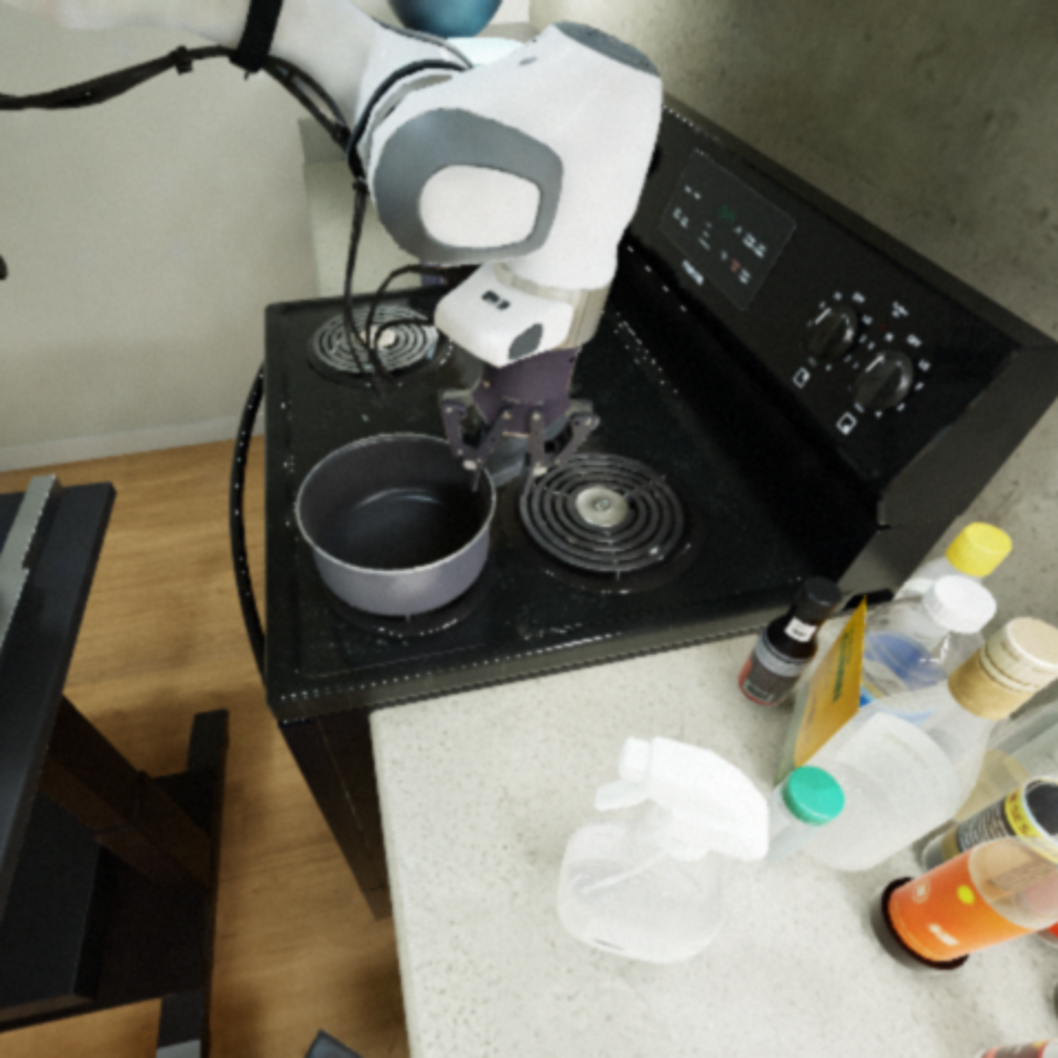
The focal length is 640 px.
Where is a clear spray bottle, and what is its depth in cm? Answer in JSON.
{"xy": [613, 884], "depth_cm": 40.7}
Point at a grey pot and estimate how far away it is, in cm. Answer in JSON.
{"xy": [371, 505], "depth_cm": 73.9}
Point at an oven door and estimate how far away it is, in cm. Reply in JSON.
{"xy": [358, 854], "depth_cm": 93.6}
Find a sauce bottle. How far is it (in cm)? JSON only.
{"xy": [1026, 871], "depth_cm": 37.6}
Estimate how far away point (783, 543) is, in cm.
70.9
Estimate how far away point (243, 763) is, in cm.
148.1
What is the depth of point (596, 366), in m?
0.959
